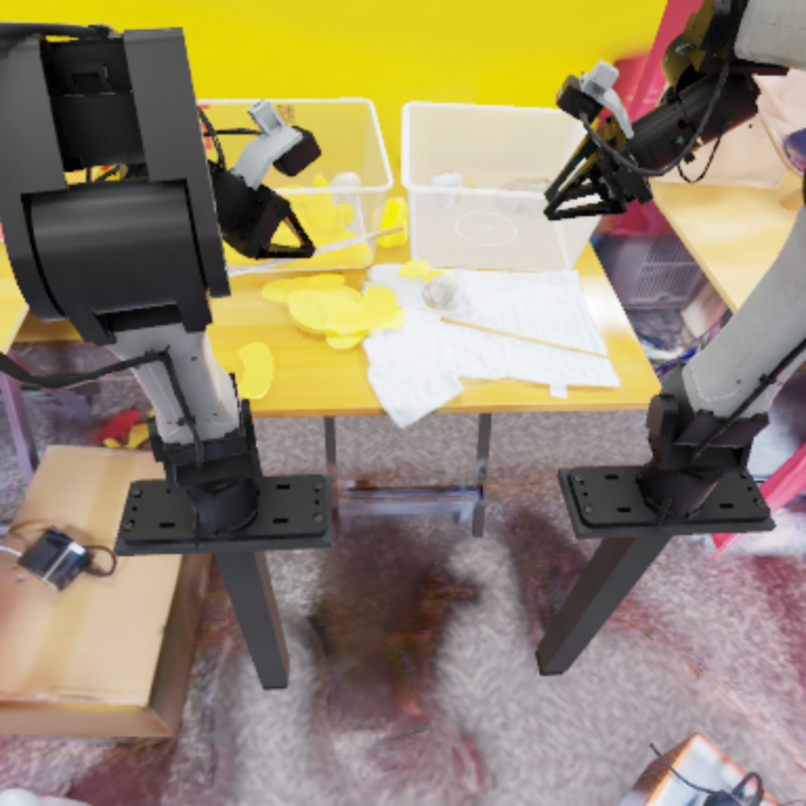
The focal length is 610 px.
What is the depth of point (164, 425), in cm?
46.1
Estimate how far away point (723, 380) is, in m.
0.50
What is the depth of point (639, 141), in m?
0.59
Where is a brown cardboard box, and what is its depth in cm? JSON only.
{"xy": [108, 668], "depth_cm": 83.4}
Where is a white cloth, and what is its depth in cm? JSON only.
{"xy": [433, 353], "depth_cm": 80.5}
